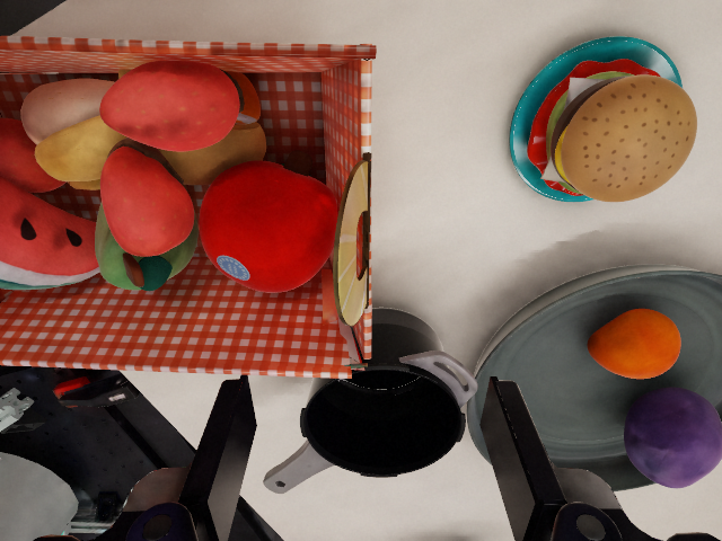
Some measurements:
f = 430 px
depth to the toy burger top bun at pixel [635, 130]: 21 cm.
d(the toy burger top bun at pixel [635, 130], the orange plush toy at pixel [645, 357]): 17 cm.
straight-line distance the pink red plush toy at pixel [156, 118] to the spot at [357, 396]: 29 cm.
